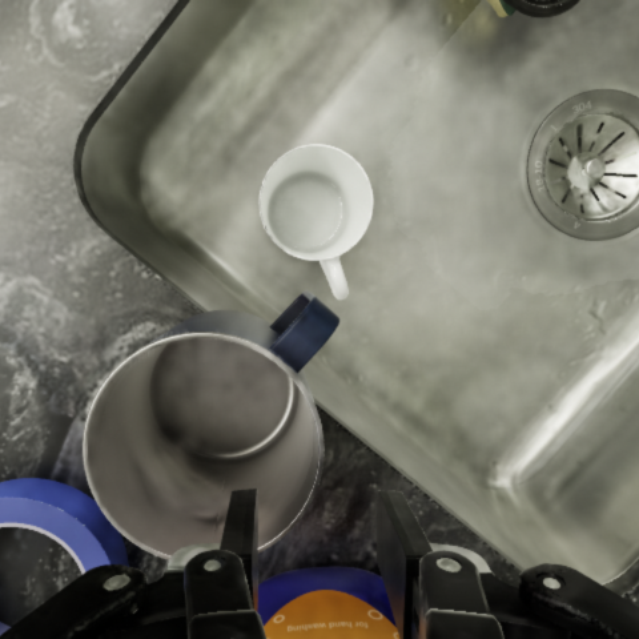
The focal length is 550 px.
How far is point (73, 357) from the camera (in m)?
0.298
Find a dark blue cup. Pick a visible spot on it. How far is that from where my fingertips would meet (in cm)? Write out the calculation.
Where the fingertips would meet: at (316, 522), depth ≈ 16.0 cm
Dark blue cup: at (167, 429), depth ≈ 29.4 cm
Ahead = object depth - fingertip depth = 29.4 - 16.0 = 13.4 cm
Right of the fingertips ≈ -7.1 cm
Down from the fingertips ≈ 0.0 cm
Total distance = √(ahead² + right² + down²) = √(13.4² + (-7.1)² + 0.0²) = 15.2 cm
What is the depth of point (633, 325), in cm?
44.5
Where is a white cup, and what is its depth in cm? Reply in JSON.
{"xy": [328, 187], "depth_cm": 42.3}
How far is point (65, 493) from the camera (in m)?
0.298
